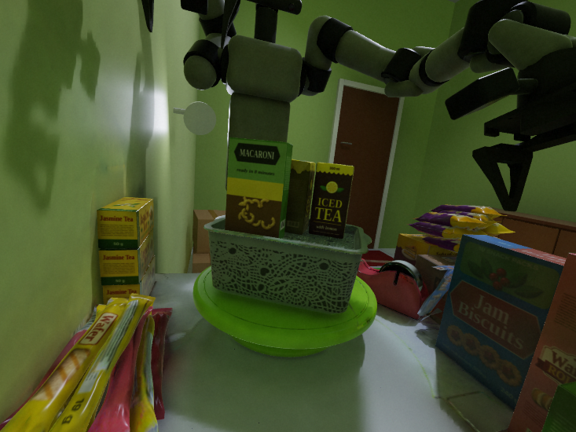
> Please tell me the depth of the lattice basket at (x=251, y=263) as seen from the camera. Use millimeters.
382
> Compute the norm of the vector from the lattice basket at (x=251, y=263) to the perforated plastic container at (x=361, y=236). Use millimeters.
183
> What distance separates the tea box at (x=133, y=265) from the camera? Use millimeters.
425
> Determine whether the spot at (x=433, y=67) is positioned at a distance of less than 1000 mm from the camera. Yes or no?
yes
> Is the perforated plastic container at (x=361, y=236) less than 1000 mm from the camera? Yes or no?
yes
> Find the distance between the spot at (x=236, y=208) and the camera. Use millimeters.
406
